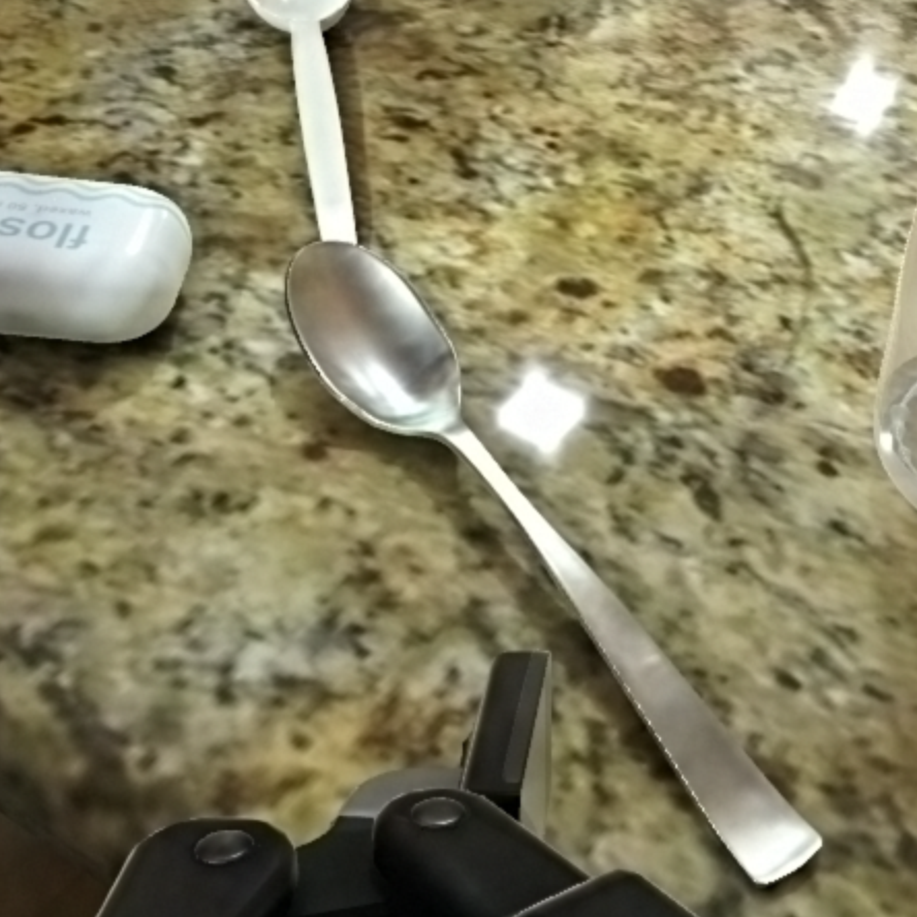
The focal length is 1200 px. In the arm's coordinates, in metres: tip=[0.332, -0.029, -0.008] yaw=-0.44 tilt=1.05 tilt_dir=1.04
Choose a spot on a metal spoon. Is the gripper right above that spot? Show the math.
Metal spoon: at (354, 341)
Going straight down, the gripper lands at: (776, 846)
Offset right in the image ≈ -0.094 m
Offset up in the image ≈ 0.113 m
Image right, in the arm's axes = (cos(yaw), sin(yaw)) = (cos(-0.44), sin(-0.44)) = (0.905, -0.426)
Image up, in the arm's axes = (-sin(yaw), cos(yaw)) = (0.426, 0.905)
Move = offset right × image right + offset up × image up = -0.094 × (0.905, -0.426) + 0.113 × (0.426, 0.905) = (-0.037, 0.142) m
Goal = tip + move = (0.332, -0.029) + (-0.037, 0.142) = (0.295, 0.113) m
Distance to move = √((-0.037)² + 0.142²) = 0.147 m
Lined up (within 0.02 m)? 0.147 ≥ 0.02, so no
